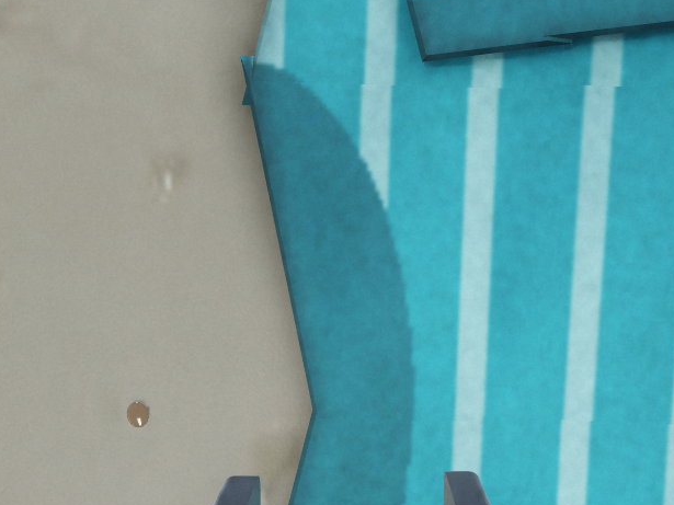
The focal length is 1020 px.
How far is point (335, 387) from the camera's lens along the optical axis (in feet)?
0.812

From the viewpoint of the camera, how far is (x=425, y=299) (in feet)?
0.802

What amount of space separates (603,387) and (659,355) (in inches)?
0.60

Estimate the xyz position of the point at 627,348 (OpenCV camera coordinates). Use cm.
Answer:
(7.0, 2.3, 24.4)

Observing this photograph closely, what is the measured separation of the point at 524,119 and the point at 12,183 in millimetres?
124

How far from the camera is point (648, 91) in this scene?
0.237 m

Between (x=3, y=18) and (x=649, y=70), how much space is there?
0.153 m

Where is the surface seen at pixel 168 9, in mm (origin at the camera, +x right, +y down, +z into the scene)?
(-40, -58, 245)

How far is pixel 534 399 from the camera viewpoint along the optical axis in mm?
246

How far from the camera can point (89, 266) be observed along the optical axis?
0.252m

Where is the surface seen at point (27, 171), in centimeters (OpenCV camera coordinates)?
(-7.5, -2.0, 25.0)

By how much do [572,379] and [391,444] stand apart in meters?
0.047

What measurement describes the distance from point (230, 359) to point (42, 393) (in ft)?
0.158

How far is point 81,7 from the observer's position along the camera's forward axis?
0.806ft

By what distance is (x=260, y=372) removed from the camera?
0.253 metres

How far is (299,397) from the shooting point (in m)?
0.253

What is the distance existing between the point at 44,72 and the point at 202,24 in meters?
0.040

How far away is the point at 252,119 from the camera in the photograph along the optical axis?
247 mm
